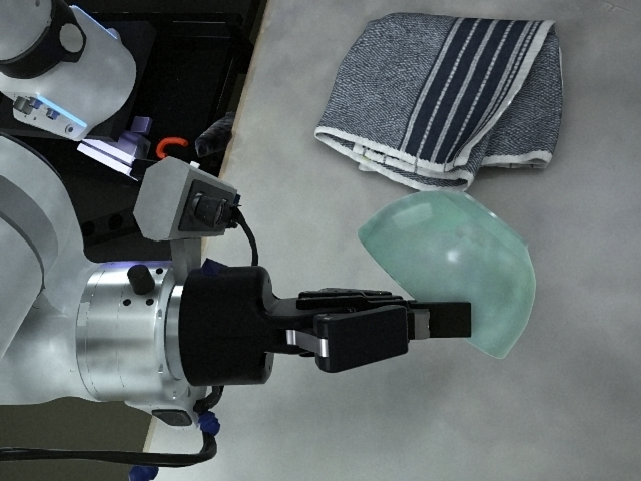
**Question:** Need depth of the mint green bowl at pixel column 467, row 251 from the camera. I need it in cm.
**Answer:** 30.5 cm

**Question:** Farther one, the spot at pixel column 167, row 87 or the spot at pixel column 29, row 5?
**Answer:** the spot at pixel column 167, row 87

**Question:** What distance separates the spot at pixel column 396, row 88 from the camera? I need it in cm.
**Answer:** 57.5 cm

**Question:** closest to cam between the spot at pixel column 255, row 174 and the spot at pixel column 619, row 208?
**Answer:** the spot at pixel column 619, row 208

